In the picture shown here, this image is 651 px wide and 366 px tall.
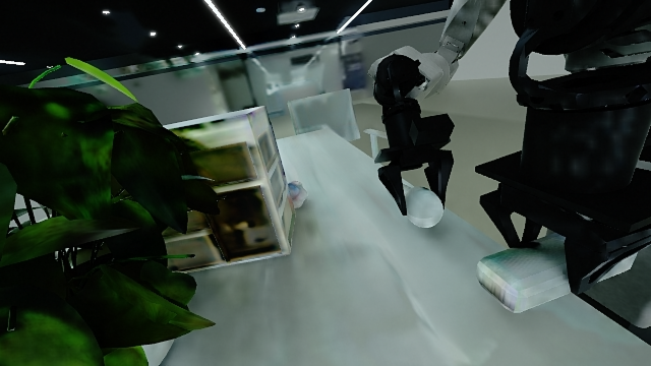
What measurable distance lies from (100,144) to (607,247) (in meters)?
0.31

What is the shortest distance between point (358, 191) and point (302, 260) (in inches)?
9.87

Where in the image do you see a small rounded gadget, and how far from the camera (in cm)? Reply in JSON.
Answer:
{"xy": [431, 214], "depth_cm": 32.7}

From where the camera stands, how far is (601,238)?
0.457ft

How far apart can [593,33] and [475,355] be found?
263 millimetres

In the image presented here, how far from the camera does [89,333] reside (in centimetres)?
13.5

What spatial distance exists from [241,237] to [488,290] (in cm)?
34.3

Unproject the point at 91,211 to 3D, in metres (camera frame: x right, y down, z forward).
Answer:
(-0.154, 0.019, 0.152)

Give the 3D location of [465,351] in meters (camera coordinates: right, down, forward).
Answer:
(0.137, 0.165, 0.227)

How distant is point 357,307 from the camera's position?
29.1 centimetres

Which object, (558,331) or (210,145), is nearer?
(558,331)

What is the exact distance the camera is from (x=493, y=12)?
1.822 ft

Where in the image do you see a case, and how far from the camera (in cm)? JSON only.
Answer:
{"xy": [543, 268], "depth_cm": 19.1}

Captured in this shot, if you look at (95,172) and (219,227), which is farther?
(219,227)

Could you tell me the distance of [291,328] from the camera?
0.28 metres

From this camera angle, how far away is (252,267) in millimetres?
393

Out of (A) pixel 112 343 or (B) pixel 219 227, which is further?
(B) pixel 219 227

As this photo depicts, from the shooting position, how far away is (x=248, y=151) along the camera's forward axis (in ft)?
1.10

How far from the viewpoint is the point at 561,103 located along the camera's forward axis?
0.13 meters
